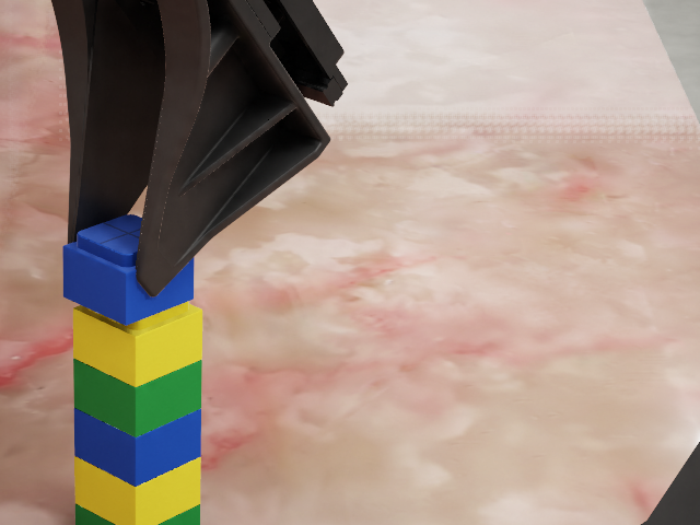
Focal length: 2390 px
The actual distance between the spot at (25, 155) and the yellow toy brick at (123, 356) is close to seventeen inches.
The camera is separated from the blue toy brick at (104, 268) by thirty-one inches.
The depth at the yellow toy brick at (123, 356) is thirty-two inches.
The z-distance from the camera to the spot at (416, 348) is forty inches.
Comparing the spot at (477, 466) with the spot at (548, 124), the object at greater depth is the spot at (548, 124).
Looking through the camera, the spot at (67, 136) is about forty-nine inches away.
